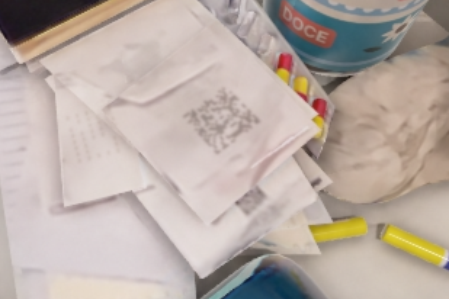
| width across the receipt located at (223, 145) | 8 centimetres. |
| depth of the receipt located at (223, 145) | 24 centimetres. |
